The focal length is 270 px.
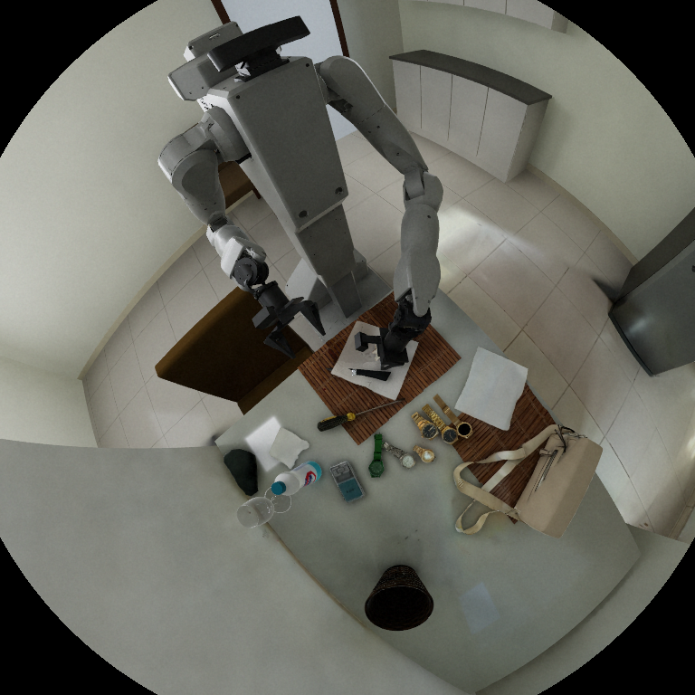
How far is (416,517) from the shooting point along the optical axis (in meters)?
0.68

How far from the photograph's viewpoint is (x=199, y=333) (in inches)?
30.36

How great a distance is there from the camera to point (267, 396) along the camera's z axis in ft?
2.84

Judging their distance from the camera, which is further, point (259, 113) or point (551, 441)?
point (551, 441)

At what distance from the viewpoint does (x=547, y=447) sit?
0.63m

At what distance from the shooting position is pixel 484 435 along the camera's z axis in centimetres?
71.2

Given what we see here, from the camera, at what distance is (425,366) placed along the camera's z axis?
2.624ft

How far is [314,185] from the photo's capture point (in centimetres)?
60.0

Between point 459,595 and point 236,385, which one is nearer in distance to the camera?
point 459,595

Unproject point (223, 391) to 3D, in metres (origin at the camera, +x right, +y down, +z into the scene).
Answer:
(-0.528, 0.188, 1.075)

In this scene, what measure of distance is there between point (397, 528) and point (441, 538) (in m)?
0.14

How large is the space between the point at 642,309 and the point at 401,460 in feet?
6.56

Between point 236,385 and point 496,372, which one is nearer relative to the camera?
point 496,372

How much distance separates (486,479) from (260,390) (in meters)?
0.99

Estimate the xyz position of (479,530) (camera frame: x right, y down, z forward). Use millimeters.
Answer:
(401, 559, 633)

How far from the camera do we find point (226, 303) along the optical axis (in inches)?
30.60

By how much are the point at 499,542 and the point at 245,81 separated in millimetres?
1302
